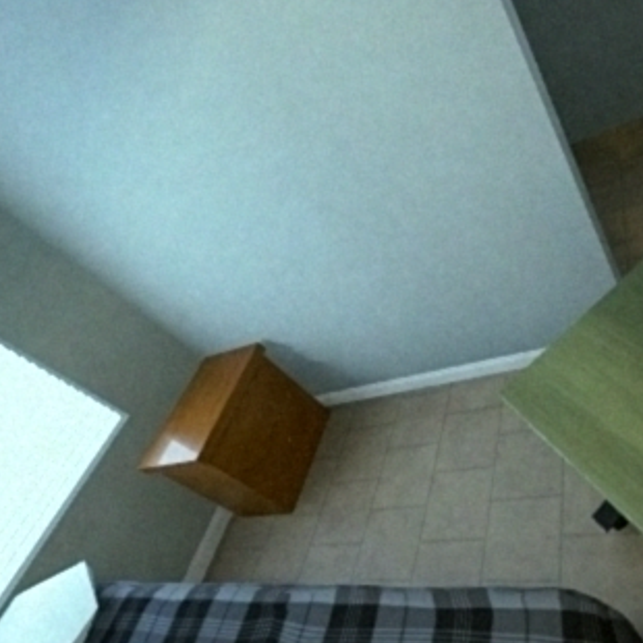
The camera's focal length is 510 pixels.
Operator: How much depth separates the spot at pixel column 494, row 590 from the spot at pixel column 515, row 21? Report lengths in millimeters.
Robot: 239 mm
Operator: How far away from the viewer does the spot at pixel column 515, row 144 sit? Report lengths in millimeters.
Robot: 1503 mm
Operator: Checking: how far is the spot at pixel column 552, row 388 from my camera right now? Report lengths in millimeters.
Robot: 1128 mm
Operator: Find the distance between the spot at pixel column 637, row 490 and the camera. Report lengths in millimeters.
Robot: 836 mm
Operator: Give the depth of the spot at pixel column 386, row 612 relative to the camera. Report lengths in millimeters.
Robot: 1215 mm
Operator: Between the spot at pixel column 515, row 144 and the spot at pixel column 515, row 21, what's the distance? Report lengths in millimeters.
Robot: 330 mm
